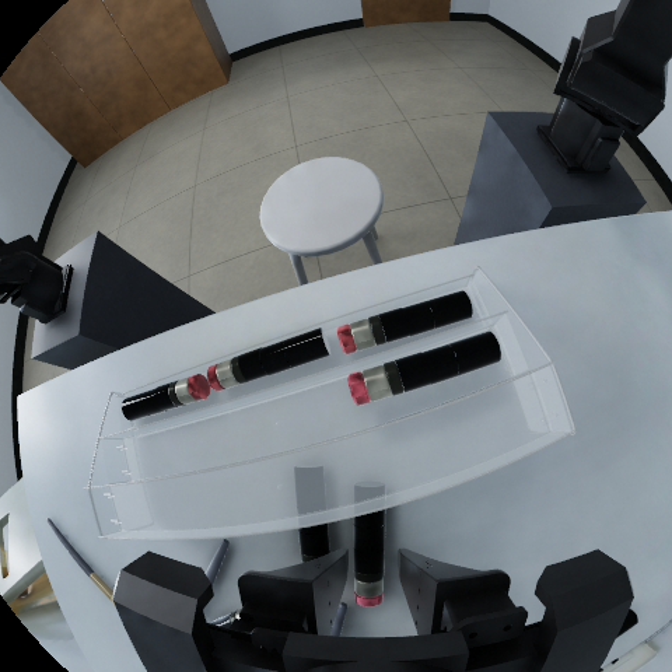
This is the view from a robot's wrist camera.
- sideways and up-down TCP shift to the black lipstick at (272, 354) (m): 0.060 to the left, 0.116 up
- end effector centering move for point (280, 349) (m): 0.055 to the left, 0.119 up
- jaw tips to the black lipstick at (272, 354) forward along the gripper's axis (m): 0.016
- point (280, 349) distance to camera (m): 0.180
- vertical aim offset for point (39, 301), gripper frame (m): 0.170 up
